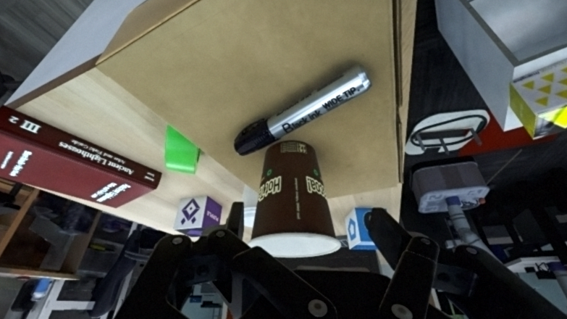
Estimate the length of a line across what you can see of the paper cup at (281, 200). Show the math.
True span ≈ 12.5 cm
Opposite edges: (267, 149), (297, 257)
Span in the image = √((297 - 267)² + (257 - 149)²) = 112 px
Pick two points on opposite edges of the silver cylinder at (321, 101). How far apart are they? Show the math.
True span ≈ 9.0 cm
Opposite edges: (271, 133), (367, 73)
Span in the image = √((367 - 271)² + (133 - 73)²) = 113 px
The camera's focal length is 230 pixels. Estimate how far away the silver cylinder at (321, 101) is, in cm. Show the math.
Distance = focal length × true span / span in the image = 230 × 9.0 / 113 = 18.3 cm
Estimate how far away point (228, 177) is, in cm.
50.5
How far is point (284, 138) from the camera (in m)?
0.252
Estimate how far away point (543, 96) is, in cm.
53.6
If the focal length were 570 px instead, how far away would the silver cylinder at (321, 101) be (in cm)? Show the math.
Distance = focal length × true span / span in the image = 570 × 9.0 / 113 = 45.4 cm
